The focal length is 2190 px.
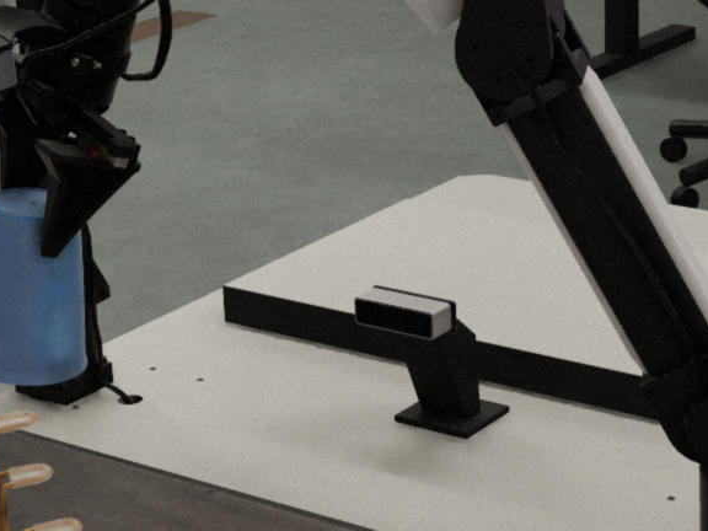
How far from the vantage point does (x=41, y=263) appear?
1351 mm

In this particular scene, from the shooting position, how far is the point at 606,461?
1.56 m

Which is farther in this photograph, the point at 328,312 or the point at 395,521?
the point at 328,312

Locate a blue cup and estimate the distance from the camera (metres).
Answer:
(35, 299), 1.356 metres

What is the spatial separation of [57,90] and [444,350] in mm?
395

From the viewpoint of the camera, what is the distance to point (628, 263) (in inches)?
51.45

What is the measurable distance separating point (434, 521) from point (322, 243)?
0.50 metres

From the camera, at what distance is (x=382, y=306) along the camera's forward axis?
1559 mm

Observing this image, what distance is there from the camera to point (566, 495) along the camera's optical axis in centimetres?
150.7

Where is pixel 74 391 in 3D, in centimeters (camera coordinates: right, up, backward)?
(-21.7, -9.8, -170.3)

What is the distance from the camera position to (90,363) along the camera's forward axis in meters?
1.71

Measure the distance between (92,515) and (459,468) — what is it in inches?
10.25

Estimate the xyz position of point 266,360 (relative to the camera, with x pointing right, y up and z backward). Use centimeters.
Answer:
(-7.1, -7.7, -176.9)

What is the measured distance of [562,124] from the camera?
4.210 ft

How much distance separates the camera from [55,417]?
5.505 feet

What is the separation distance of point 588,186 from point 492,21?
0.12 meters

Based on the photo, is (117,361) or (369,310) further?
(117,361)

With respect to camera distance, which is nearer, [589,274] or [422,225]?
[589,274]
